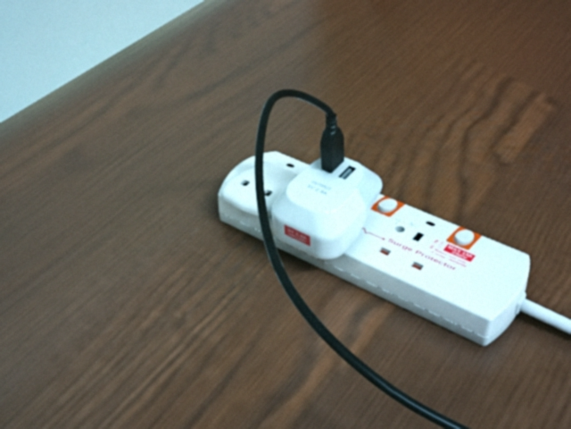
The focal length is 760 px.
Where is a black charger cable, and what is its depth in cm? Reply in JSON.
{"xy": [290, 288], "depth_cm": 31.1}
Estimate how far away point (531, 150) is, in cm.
57.0
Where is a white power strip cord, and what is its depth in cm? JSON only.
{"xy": [554, 319], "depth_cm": 43.5}
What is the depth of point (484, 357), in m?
0.43
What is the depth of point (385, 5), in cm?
74.5
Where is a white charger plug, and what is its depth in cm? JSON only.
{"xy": [309, 203], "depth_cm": 44.7}
